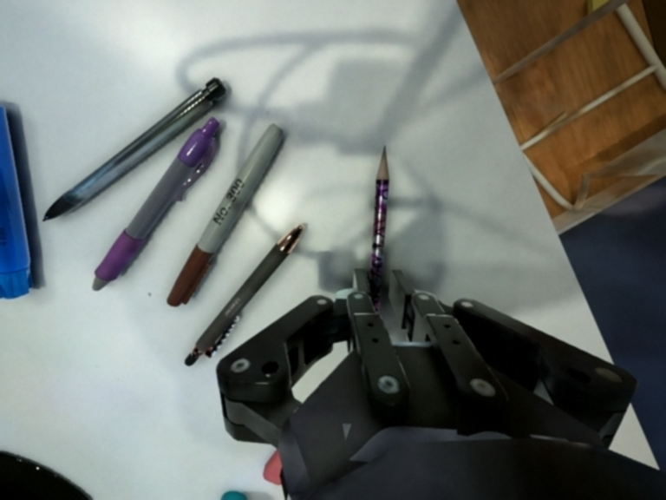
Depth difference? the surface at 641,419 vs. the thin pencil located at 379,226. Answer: 23.6 cm more distance.
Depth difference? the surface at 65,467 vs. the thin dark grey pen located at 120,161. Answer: 9.2 cm more distance.
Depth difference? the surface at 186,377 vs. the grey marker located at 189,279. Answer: 3.9 cm more distance.
